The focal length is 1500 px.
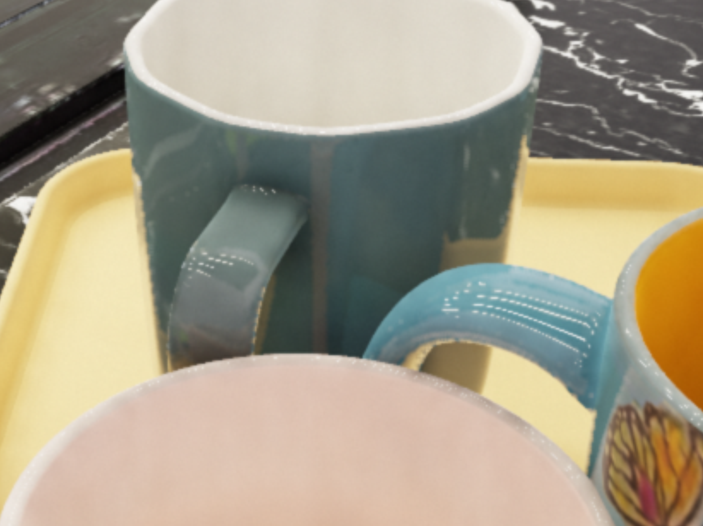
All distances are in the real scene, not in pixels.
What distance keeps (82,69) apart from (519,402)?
23.9 cm

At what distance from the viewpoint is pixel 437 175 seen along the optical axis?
0.277 m

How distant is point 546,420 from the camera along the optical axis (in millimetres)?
385

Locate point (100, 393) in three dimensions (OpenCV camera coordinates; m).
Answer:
(-0.065, 0.034, 0.385)

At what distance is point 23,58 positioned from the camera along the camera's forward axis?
0.556 metres

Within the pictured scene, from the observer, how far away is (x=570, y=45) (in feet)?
1.935

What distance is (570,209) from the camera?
1.556ft

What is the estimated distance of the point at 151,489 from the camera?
249 mm

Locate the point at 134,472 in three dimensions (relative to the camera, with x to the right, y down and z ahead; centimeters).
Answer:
(-3.6, 3.4, 24.4)

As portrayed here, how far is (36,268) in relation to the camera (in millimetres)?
420

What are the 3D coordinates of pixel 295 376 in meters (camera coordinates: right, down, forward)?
(-0.009, 0.019, 0.249)

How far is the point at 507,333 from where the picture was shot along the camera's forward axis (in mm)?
237

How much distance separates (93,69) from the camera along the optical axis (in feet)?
1.808
